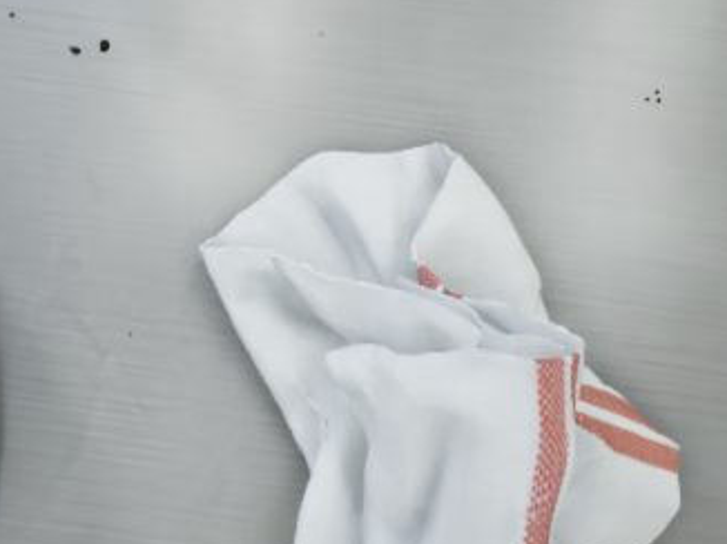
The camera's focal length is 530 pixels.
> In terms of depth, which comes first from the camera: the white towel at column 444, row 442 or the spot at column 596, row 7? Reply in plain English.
Between the spot at column 596, row 7 and the white towel at column 444, row 442, the nearer to the camera turns out to be the white towel at column 444, row 442.
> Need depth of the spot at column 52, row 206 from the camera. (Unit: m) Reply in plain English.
Measured from the camera, the spot at column 52, row 206 is 0.229m away.
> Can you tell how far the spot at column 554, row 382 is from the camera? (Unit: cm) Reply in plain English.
The spot at column 554, row 382 appears at a camera distance of 14.4cm.
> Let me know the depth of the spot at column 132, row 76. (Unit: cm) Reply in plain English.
From the viewpoint of this photo, the spot at column 132, row 76 is 22.8cm away.
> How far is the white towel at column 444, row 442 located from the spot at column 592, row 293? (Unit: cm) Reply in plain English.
As the crow flies, the white towel at column 444, row 442 to the spot at column 592, row 293 is 10.9cm.
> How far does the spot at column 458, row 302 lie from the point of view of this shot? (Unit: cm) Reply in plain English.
The spot at column 458, row 302 has a depth from the camera of 17.2cm.
